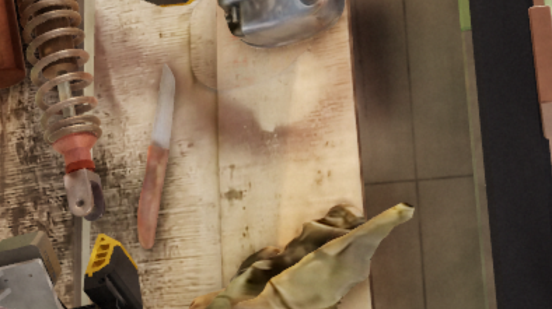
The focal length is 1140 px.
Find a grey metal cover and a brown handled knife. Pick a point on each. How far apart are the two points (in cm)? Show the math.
Grey metal cover: at (282, 3), depth ≈ 104.0 cm
Brown handled knife: at (149, 189), depth ≈ 108.0 cm
Offset in the image plane ≈ 21.4 cm
Depth offset = 108.0 - 104.0 = 4.0 cm
Total distance = √(offset in the image plane² + depth offset²) = √(21.4² + 4.0²) = 21.8 cm
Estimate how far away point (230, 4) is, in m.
1.070
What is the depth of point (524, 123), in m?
0.571
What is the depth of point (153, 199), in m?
1.076
